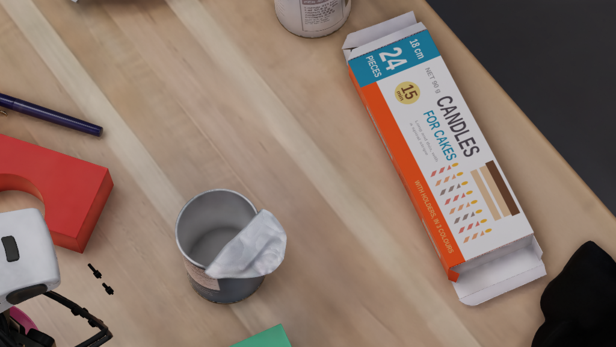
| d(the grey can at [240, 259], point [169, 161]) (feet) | 0.6 |
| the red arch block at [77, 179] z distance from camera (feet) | 5.7 |
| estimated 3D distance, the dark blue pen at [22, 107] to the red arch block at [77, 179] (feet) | 0.4 |
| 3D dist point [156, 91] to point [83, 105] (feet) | 0.2 |
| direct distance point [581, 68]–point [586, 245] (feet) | 4.1 |
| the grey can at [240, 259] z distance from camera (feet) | 5.3 |
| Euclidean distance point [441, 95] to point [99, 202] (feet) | 1.1 |
